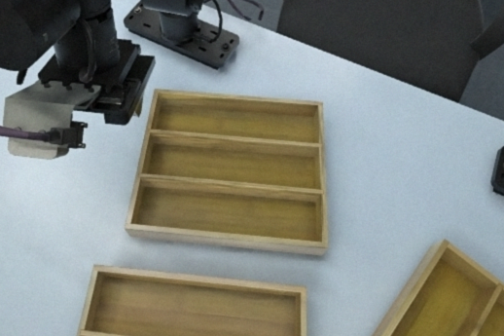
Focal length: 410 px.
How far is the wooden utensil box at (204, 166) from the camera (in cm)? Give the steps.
Physical size ≈ 25.2 cm
Endpoints: (139, 160), (325, 179)
Apparent size = √((325 − 139)² + (179 − 160)²) = 187 px
Depth = focal length × physical size ÷ apparent size = 410 × 25.2 ÷ 187 = 55.3 cm
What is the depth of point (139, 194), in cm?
54.8
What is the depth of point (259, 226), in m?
0.546
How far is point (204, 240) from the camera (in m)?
0.521
